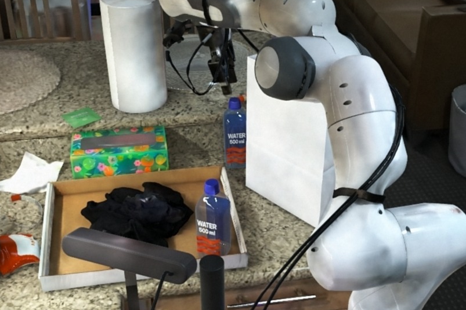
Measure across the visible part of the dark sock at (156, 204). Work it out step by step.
Real span: about 12.2 cm
Endpoints: (136, 194), (183, 218)
Span in the image = sqrt((183 - 136)^2 + (218 - 194)^2) = 53 px
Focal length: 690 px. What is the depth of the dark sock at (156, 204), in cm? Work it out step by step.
Depth = focal length * real span / span in the image = 690 * 12.2 / 53 = 158.8 cm
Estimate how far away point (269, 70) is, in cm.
109.6
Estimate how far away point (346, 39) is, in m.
1.179
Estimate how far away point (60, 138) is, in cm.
169.2
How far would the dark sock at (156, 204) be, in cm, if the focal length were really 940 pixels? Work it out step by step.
Depth = focal length * real span / span in the image = 940 * 12.2 / 53 = 216.4 cm
